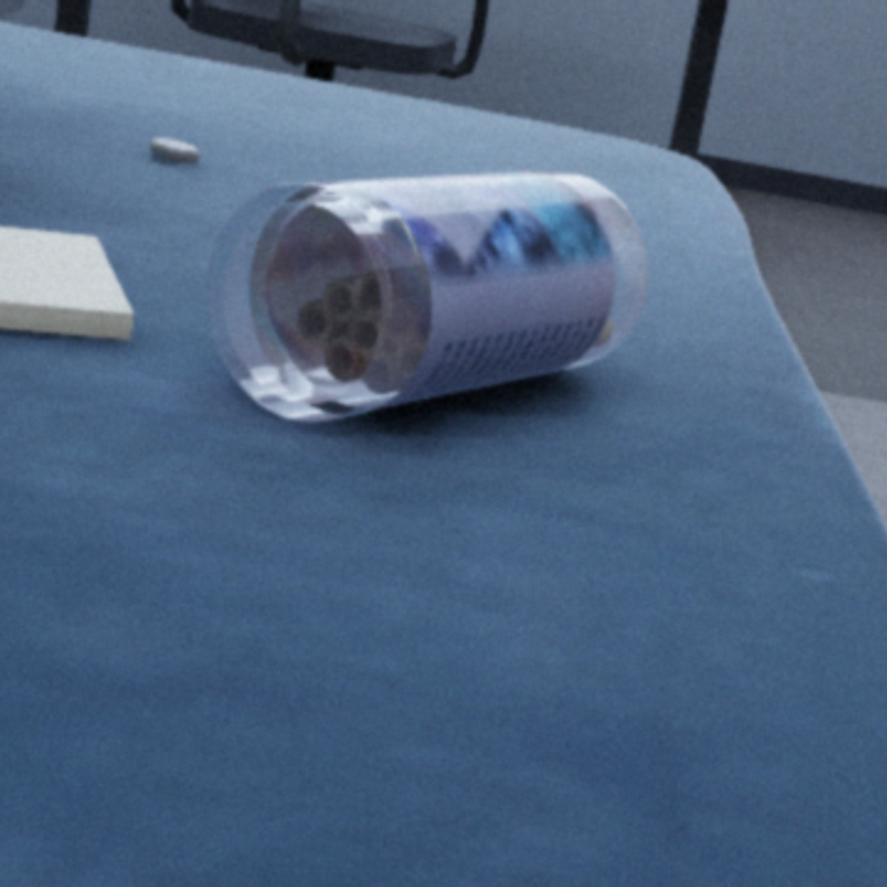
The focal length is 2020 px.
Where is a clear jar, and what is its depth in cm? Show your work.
Location: (501, 272)
Edge pixels: (489, 172), (519, 379)
Apparent span = √((519 - 489)² + (379 - 172)²) = 209 px
Real span ≈ 5.0 cm
Depth = focal length · real span / apparent span = 2020 · 5.0 / 209 = 48.3 cm
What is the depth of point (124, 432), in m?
0.416
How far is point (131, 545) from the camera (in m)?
0.356
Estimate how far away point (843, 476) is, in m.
0.486
